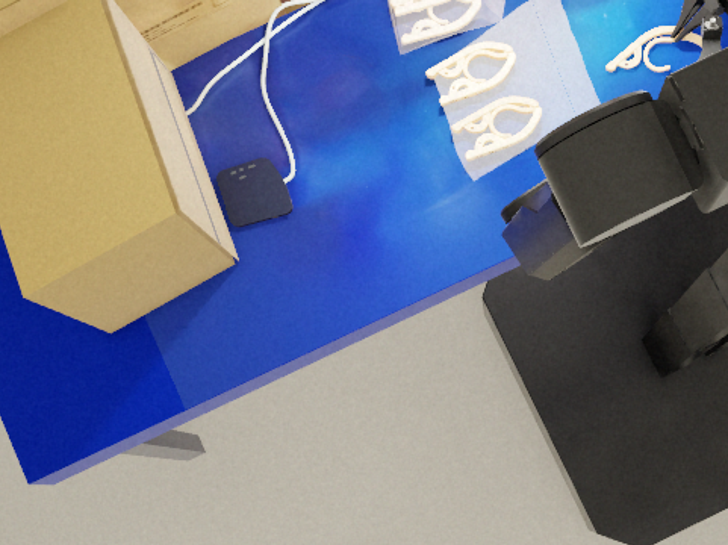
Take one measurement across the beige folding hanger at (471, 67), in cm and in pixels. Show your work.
Actual size ~ 6.8 cm
Opposite edges: (463, 50), (483, 90)
Size in pixels = sqrt((483 - 463)**2 + (90 - 50)**2) = 45 px
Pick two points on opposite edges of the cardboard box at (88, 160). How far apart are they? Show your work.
Actual size ~ 42.0 cm
Opposite edges: (36, 16), (144, 314)
Size in pixels = sqrt((144 - 36)**2 + (314 - 16)**2) = 317 px
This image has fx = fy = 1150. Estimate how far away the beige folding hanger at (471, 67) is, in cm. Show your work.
Distance = focal length * actual size / size in pixels = 1150 * 6.8 / 45 = 173.8 cm
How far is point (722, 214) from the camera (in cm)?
216.3
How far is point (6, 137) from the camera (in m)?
1.368
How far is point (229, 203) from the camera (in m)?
1.655
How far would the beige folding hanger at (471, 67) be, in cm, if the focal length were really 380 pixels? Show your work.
Distance = focal length * actual size / size in pixels = 380 * 6.8 / 45 = 57.4 cm
